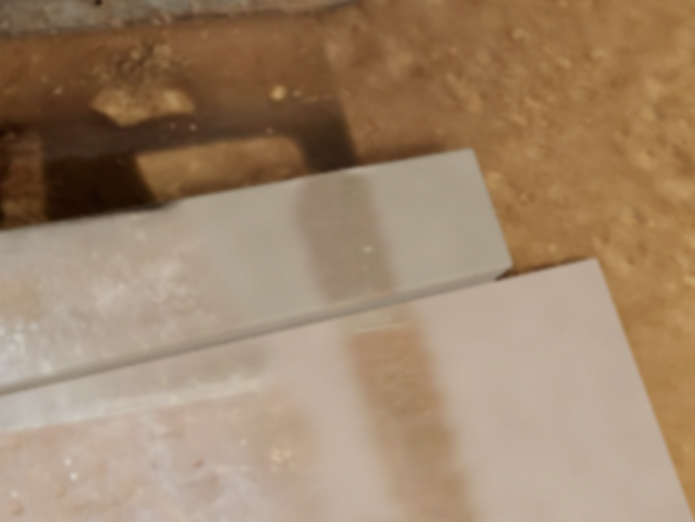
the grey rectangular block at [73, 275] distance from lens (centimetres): 74.9
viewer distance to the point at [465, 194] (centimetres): 86.5
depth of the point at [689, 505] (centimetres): 88.2
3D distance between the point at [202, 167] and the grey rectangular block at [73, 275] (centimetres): 16.5
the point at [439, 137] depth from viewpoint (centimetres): 93.6
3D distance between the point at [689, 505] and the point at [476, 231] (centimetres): 31.4
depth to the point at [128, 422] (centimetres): 75.7
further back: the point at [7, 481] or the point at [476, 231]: point at [476, 231]
